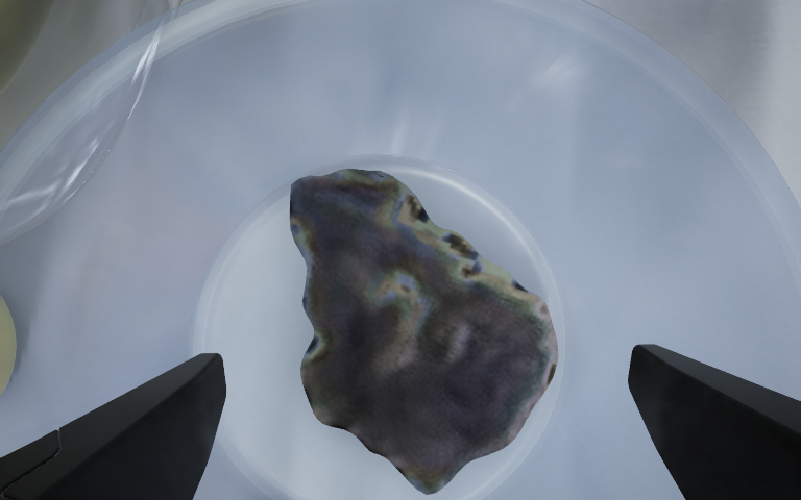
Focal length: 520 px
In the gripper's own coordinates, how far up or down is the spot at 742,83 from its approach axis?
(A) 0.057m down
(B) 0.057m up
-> B
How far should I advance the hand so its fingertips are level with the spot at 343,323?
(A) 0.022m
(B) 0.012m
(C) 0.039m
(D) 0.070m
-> C
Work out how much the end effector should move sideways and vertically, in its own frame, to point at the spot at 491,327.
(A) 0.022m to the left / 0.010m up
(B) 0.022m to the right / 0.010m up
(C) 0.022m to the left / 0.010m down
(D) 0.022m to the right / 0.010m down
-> D
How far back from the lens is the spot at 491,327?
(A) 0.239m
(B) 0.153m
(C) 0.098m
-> B
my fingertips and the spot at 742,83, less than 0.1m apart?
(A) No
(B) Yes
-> A
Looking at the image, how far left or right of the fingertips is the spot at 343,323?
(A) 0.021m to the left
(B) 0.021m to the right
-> A
